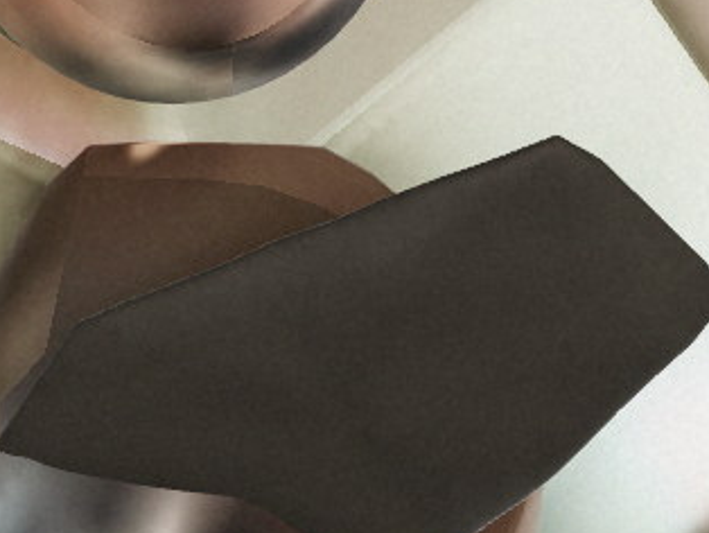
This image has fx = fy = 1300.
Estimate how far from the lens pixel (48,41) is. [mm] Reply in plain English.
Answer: Its depth is about 72 mm.
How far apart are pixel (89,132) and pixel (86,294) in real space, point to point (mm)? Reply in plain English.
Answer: Looks like 39 mm.
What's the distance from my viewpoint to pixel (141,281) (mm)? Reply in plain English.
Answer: The depth is 94 mm.
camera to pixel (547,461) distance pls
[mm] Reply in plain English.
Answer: Close to 92 mm.
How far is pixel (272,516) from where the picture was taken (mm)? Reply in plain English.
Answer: Depth: 93 mm.
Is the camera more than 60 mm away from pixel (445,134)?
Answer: Yes.
